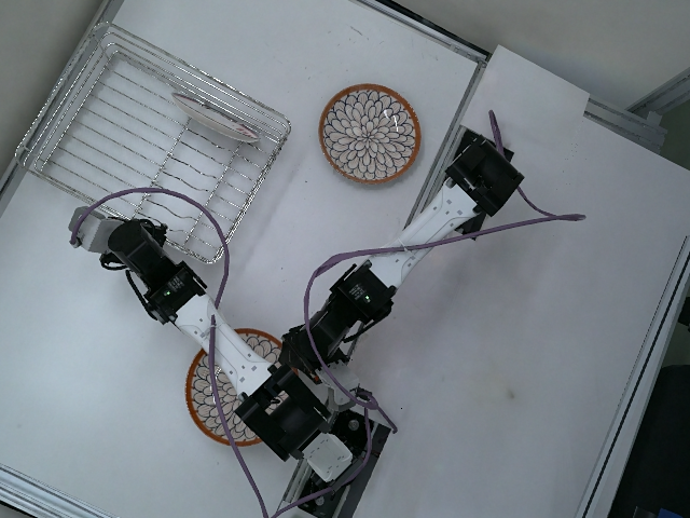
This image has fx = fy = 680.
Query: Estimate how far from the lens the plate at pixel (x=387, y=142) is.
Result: 1.37m.
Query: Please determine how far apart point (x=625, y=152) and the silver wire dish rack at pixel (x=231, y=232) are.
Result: 0.85m.
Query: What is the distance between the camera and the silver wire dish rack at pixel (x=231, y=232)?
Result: 1.23m.
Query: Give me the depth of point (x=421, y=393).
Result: 1.31m.
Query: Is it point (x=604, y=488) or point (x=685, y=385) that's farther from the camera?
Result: Point (x=685, y=385).
